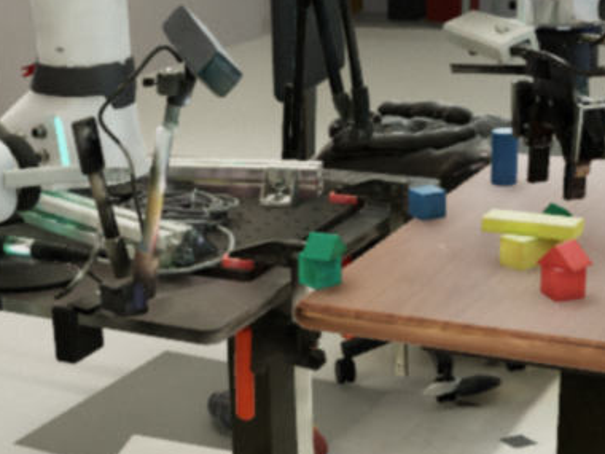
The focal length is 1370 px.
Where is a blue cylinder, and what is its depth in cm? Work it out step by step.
Location: (500, 163)
Edges: (503, 186), (505, 127)
Apparent size = √((505 − 503)² + (186 − 127)²) = 59 px
Real size ≈ 6.6 cm
Depth = focal length × real size ÷ apparent size = 1370 × 6.6 ÷ 59 = 153.3 cm
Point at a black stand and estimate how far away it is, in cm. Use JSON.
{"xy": [10, 276], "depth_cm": 149.4}
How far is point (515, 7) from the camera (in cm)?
136.6
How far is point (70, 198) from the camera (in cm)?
161.3
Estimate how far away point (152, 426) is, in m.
2.82
